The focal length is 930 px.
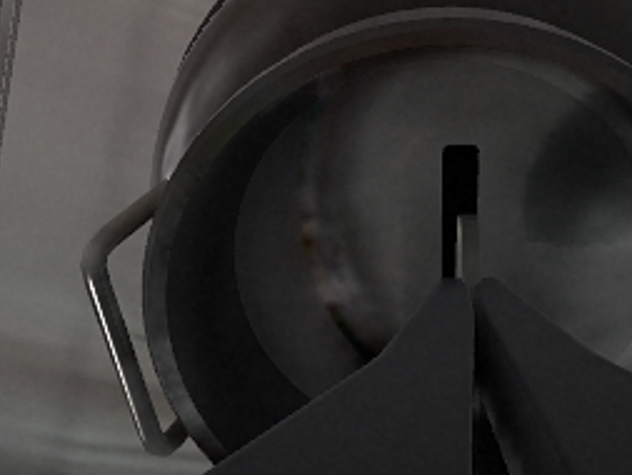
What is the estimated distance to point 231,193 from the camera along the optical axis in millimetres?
129

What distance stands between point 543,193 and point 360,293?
30mm

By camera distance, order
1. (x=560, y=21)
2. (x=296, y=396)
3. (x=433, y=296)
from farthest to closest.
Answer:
(x=296, y=396)
(x=560, y=21)
(x=433, y=296)

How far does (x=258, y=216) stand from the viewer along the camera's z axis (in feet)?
0.430

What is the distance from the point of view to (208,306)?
133 millimetres

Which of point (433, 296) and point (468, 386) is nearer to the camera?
point (468, 386)

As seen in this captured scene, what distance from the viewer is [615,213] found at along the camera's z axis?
125 millimetres

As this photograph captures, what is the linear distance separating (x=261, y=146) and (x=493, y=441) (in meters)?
0.053

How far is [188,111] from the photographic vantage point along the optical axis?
0.132 meters

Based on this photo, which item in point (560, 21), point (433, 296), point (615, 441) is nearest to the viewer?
point (615, 441)

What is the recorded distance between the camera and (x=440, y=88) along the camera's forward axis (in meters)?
0.121

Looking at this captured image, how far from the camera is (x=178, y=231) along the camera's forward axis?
11.7cm

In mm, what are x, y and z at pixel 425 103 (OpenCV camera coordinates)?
(15, -18, 122)

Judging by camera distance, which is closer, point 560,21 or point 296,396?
point 560,21

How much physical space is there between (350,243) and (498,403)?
57 millimetres

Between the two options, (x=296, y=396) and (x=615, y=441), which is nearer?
(x=615, y=441)

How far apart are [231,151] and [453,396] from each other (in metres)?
0.068

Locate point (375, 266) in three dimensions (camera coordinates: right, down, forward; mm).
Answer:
(9, 4, 132)

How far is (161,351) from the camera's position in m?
0.121

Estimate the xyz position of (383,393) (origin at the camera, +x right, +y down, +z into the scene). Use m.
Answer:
(0.005, 0.010, 0.062)

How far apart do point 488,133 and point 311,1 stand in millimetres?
29

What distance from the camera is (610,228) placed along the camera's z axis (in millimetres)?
126
